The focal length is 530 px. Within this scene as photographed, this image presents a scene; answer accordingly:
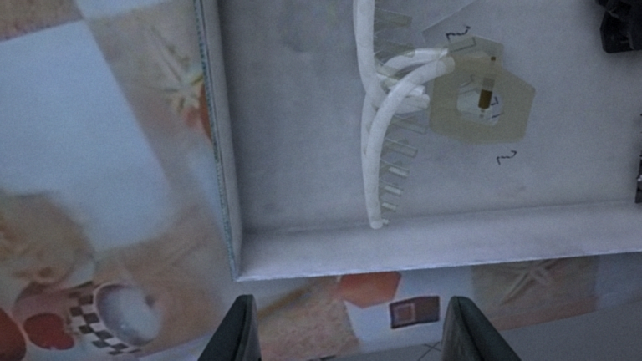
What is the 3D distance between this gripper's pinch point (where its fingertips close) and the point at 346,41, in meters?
0.106

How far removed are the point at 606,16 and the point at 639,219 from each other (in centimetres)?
9.8

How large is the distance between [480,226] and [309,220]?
2.95 inches

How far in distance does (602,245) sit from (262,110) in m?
0.152

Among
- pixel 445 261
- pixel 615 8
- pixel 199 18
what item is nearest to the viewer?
pixel 199 18

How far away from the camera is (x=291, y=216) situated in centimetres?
22.4

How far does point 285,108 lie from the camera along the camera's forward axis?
19.4 centimetres

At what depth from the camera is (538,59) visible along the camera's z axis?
7.69 inches

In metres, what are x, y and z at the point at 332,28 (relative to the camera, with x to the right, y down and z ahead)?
(0.004, -0.052, 0.179)

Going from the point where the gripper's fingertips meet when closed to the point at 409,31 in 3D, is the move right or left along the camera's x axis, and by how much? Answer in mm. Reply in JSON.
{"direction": "right", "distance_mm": 25}

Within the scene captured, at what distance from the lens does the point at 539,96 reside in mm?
205

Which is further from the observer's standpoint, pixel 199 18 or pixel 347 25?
pixel 347 25

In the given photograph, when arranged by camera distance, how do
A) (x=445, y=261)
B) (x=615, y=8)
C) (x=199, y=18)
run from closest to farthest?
(x=199, y=18) < (x=615, y=8) < (x=445, y=261)

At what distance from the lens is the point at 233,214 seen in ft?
0.659

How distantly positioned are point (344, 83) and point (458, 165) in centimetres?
6.3

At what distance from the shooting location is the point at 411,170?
0.218m

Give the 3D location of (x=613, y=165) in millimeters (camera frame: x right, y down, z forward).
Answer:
(127, -7, 229)

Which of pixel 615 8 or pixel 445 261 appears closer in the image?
pixel 615 8

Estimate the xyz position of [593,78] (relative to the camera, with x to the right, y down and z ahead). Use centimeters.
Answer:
(10.5, -3.9, 20.3)

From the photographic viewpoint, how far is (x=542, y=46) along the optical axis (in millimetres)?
192

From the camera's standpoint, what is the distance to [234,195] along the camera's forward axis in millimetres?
205

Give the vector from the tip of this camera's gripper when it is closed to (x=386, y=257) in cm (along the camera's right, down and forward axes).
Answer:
(2.1, 0.3, 10.7)

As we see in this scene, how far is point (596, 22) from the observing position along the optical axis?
18.9 cm

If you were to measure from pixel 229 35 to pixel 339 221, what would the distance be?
0.307ft

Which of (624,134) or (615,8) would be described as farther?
(624,134)

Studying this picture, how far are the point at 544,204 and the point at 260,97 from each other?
13.8 centimetres
